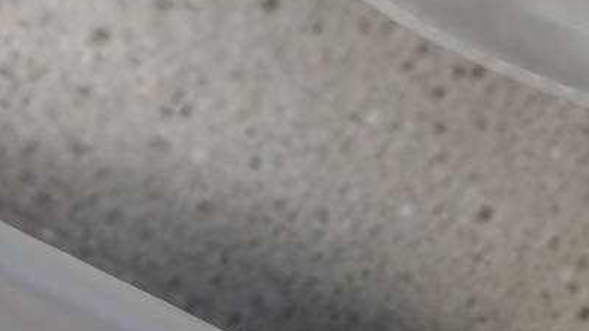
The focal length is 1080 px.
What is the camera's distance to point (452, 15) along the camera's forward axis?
643 millimetres

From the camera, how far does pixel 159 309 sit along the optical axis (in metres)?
0.288

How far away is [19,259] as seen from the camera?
0.268m

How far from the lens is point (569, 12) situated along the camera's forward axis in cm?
48.5

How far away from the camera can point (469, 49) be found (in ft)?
2.409

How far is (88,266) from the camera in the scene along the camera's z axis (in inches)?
11.31

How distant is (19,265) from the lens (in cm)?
26.5

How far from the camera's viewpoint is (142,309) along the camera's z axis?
11.11 inches
